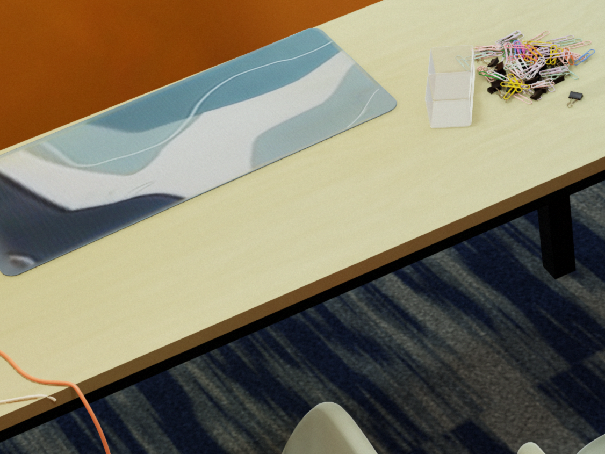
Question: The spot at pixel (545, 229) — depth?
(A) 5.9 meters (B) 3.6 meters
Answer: B

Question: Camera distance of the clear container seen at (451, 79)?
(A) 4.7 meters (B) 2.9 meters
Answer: B

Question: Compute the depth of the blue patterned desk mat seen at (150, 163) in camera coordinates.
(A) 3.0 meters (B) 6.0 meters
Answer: A

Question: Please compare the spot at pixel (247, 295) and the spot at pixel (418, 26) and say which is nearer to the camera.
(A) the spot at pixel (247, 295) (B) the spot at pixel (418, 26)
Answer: A

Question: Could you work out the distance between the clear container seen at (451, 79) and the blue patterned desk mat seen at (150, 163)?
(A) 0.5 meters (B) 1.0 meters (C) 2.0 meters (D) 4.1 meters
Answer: A

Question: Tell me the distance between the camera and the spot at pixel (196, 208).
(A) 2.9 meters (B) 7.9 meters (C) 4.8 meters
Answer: A

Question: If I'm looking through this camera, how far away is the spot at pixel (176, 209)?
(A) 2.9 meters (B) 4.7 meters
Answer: A

